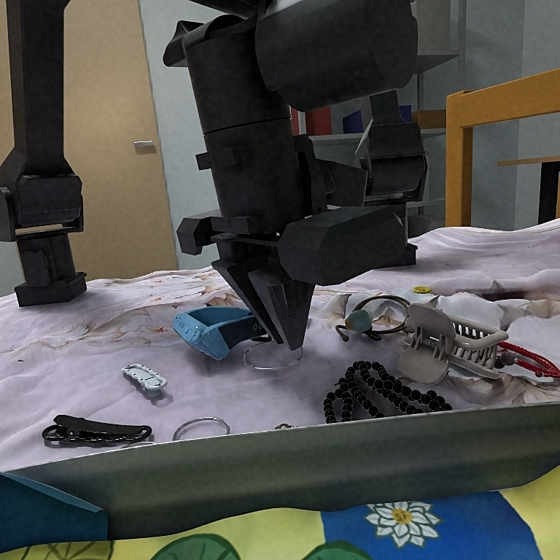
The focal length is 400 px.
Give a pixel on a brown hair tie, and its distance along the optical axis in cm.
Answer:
(358, 323), 33.1 cm

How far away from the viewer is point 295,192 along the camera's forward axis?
0.832ft

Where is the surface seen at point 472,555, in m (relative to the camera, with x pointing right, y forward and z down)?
(0.068, 0.143, 0.098)

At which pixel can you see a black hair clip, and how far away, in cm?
(102,429), 23.4 cm

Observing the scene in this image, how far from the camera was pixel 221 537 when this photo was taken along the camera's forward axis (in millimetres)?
157

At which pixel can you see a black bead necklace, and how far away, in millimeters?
[437, 404], 221 millimeters

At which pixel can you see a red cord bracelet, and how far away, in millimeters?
(510,359), 264 millimeters

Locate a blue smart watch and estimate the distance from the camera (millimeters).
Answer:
(219, 331), 313 millimeters

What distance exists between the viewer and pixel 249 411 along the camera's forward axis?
0.848 ft

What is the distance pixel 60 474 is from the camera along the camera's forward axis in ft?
0.528

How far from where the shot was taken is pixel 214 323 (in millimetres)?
362

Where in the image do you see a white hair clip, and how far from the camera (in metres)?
(144, 378), 0.290 metres

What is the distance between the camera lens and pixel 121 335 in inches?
15.35

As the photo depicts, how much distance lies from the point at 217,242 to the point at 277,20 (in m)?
0.150

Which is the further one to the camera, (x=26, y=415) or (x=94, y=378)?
(x=94, y=378)

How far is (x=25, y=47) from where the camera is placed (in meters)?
0.381

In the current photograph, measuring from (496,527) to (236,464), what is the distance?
4.08 inches

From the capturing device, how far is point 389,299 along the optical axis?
15.02 inches

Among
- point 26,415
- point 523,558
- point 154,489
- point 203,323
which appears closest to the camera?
point 523,558

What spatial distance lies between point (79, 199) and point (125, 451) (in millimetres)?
402

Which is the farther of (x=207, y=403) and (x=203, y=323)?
(x=203, y=323)

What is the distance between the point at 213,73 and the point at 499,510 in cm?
25.1

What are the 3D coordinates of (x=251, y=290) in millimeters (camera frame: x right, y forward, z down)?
(-20, 291, 8)
